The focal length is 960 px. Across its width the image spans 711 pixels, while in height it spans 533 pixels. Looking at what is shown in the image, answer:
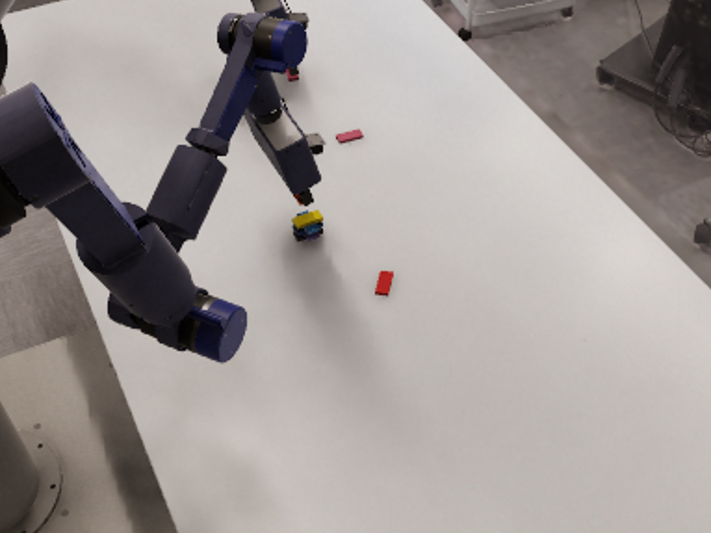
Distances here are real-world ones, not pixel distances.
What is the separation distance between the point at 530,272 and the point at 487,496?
378mm

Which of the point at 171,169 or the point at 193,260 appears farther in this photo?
the point at 193,260

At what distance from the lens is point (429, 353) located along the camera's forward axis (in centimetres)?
128.2

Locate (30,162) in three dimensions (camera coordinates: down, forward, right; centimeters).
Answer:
(-7.4, 68.6, -23.1)

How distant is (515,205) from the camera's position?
1482 millimetres

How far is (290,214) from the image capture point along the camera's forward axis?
4.842ft

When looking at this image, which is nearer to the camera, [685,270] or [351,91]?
[685,270]

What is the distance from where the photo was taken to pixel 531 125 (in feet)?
5.31

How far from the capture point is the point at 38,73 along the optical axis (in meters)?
1.75

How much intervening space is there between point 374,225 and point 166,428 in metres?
0.45

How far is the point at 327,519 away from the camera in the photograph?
3.660 ft

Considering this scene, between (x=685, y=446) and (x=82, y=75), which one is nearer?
(x=685, y=446)

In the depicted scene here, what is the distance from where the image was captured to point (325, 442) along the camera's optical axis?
46.77 inches

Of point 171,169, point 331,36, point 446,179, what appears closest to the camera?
point 171,169

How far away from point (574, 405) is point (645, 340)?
154mm

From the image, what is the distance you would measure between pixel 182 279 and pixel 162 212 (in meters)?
0.15

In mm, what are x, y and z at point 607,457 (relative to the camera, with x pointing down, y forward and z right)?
(234, 1165, 309)

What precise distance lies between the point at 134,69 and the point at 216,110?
69.8cm

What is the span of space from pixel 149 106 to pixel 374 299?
1.952ft

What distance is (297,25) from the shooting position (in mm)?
1126

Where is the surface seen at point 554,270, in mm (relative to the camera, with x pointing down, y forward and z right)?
(5, 1384, 288)

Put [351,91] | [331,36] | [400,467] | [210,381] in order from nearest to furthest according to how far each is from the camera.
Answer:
[400,467]
[210,381]
[351,91]
[331,36]

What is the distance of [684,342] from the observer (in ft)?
4.22
